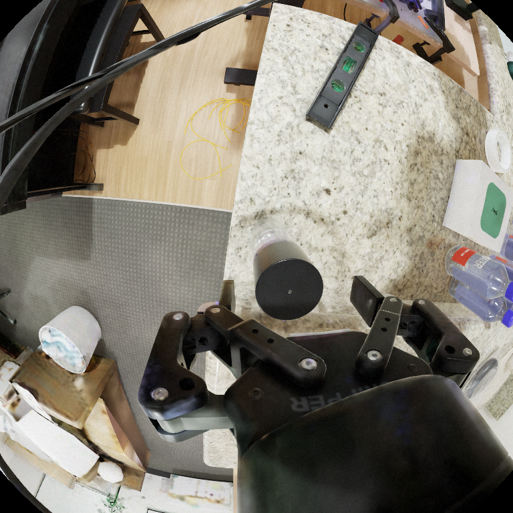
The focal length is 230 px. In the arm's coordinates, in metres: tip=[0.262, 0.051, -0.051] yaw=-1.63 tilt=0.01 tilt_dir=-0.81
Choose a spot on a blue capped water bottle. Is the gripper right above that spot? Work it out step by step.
Blue capped water bottle: at (477, 272)
Where the gripper would land: (290, 278)
Gap right in the image ≈ 0.356 m
Gap up in the image ≈ -0.043 m, after correcting for the viewing angle (in raw pixels, the point is above the landing spot)
Image right, in the arm's axes = (cos(yaw), sin(yaw)) = (cos(-1.63), sin(-1.63)) = (-0.059, -0.998)
Image up, in the arm's axes = (-sin(yaw), cos(yaw)) = (0.998, -0.059)
Move = gap right × image right + gap up × image up = 0.356 × (-0.059, -0.998) + (-0.043) × (0.998, -0.059) = (-0.064, -0.353) m
New position = tip + move = (0.262, 0.051) + (-0.064, -0.353) = (0.198, -0.302) m
Length of the move = √((-0.064)² + (-0.353)²) = 0.359 m
Lined up (within 0.02 m)? 0.359 ≥ 0.02, so no
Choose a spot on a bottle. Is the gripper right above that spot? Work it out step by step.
Bottle: at (268, 235)
Where the gripper would land: (290, 278)
Gap right in the image ≈ -0.011 m
Gap up in the image ≈ 0.019 m
Image right, in the arm's axes = (cos(yaw), sin(yaw)) = (cos(-1.63), sin(-1.63)) = (-0.059, -0.998)
Image up, in the arm's axes = (-sin(yaw), cos(yaw)) = (0.998, -0.059)
Move = gap right × image right + gap up × image up = -0.011 × (-0.059, -0.998) + 0.019 × (0.998, -0.059) = (0.020, 0.010) m
New position = tip + move = (0.262, 0.051) + (0.020, 0.010) = (0.282, 0.061) m
Length of the move = √(0.020² + 0.010²) = 0.022 m
Lined up (within 0.02 m)? 0.022 ≥ 0.02, so no
